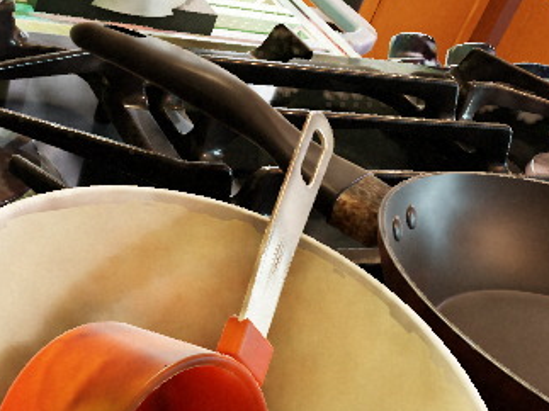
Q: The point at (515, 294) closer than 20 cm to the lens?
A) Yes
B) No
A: B
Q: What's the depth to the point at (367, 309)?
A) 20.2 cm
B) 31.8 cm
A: A
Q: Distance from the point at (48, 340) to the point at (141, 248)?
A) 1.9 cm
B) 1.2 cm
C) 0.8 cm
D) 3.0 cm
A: D
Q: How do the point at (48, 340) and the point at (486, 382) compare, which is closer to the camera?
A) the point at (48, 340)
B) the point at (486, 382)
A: A
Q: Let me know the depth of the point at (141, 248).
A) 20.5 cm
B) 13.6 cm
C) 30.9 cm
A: A
